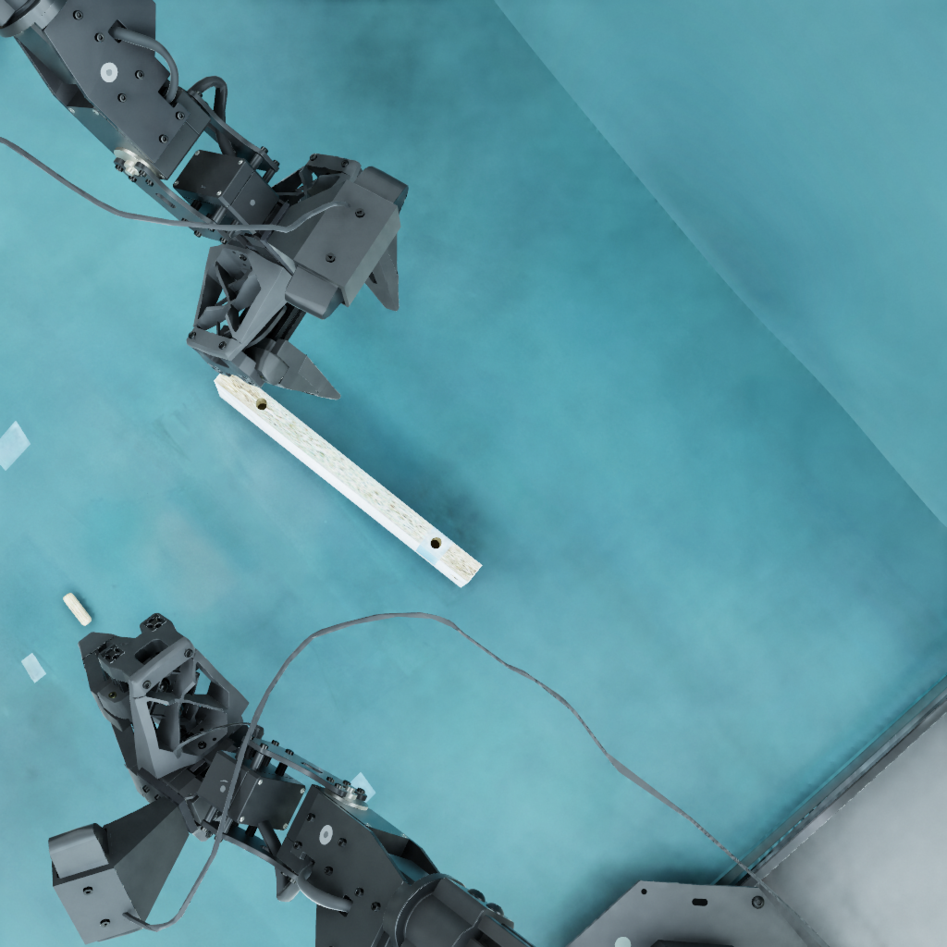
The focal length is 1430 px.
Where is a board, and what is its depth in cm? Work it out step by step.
Pixel: (353, 490)
Edges: (218, 375), (472, 577)
Apparent size = sqrt((472 - 218)**2 + (577 - 375)**2) = 325 px
Actual size ~ 22.0 cm
Distance = focal length * actual size / apparent size = 1430 * 22.0 / 325 = 96.8 cm
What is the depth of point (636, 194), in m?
1.073
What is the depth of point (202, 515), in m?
1.005
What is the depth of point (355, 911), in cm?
71.9
